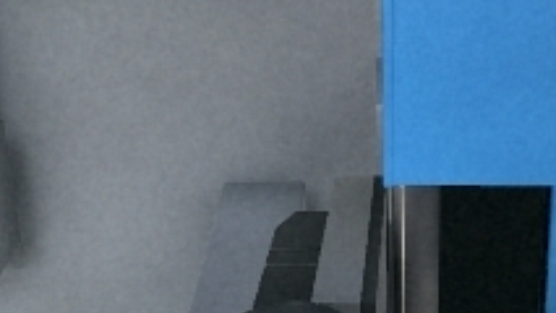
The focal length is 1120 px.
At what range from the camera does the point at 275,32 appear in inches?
12.32

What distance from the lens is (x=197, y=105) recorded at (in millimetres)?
323

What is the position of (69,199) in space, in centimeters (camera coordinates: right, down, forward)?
(-6.0, 1.3, 33.7)

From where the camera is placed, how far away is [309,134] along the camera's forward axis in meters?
0.324

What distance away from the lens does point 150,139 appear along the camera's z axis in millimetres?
328

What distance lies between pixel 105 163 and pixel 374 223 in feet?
0.689

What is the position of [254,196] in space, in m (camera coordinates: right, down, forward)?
(-0.006, 0.011, 0.321)

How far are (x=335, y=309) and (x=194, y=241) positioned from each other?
0.749 ft

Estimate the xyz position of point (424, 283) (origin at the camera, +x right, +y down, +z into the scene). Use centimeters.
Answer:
(1.7, 1.4, 12.6)

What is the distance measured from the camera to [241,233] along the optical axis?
0.986ft

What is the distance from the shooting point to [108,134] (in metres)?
0.328

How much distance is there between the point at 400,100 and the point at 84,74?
0.709ft

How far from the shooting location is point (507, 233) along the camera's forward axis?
123 millimetres

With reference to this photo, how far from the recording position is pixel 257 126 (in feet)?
1.064

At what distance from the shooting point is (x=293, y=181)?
0.330 metres
